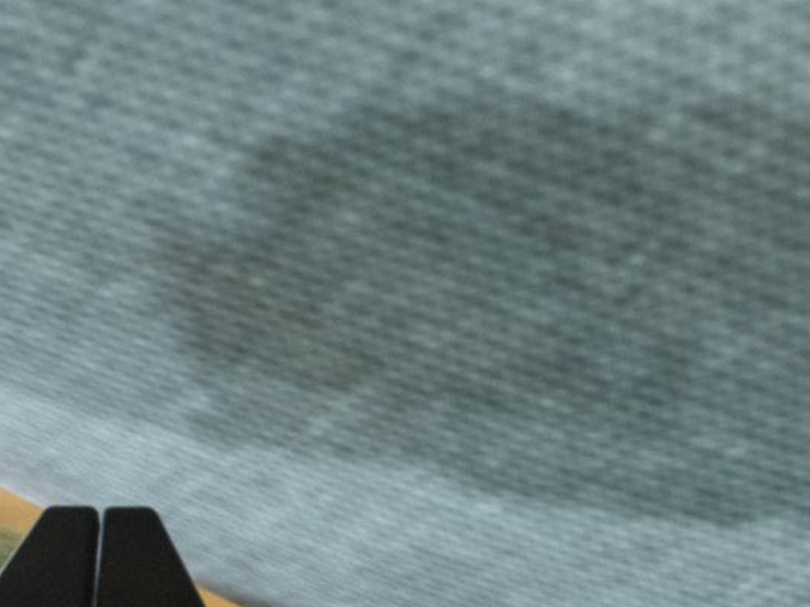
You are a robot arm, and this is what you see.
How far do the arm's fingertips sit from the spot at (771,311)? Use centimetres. 5.5
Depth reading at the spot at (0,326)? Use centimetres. 14.3
